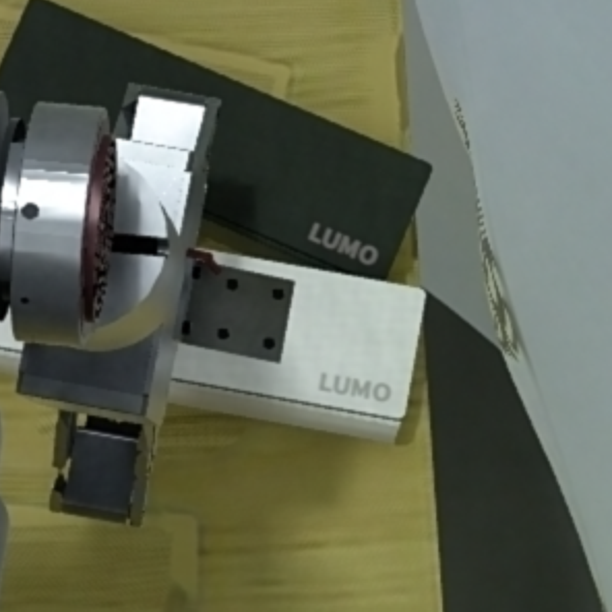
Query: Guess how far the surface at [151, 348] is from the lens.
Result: Approx. 112.8 centimeters.
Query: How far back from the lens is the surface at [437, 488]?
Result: Approx. 213.6 centimeters.
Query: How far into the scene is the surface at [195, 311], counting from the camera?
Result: Approx. 119.6 centimeters.
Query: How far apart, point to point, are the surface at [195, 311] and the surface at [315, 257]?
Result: Approx. 16.5 centimeters.
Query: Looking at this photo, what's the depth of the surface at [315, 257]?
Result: Approx. 135.5 centimeters.
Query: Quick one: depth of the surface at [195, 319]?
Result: Approx. 119.6 centimeters.
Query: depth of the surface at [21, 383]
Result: Approx. 112.8 centimeters.
